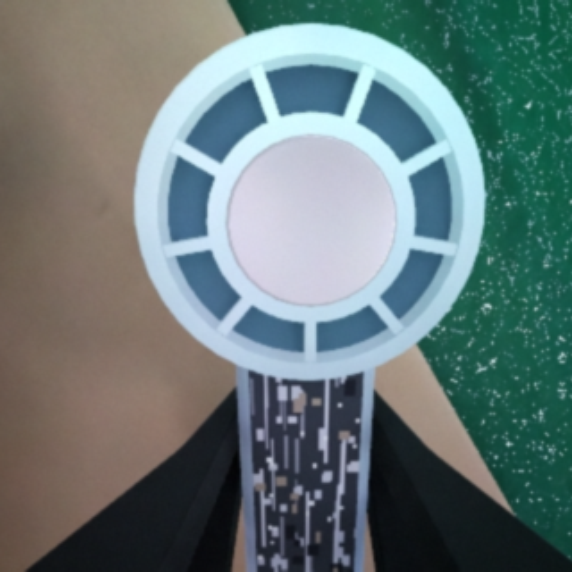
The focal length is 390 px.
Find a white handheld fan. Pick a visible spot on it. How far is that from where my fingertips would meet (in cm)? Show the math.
Where the fingertips would meet: at (304, 403), depth ≈ 11.0 cm
White handheld fan: at (279, 261), depth ≈ 5.6 cm
Forward = object depth − fingertip depth = 5.6 − 11.0 = -5.4 cm
Right of the fingertips ≈ -0.4 cm
Down from the fingertips ≈ -3.7 cm
Straight-line distance = √(forward² + right² + down²) = √((-5.4)² + (-0.4)² + (-3.7)²) = 6.6 cm
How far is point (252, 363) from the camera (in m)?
0.062
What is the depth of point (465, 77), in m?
0.164
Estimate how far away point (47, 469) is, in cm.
17.0
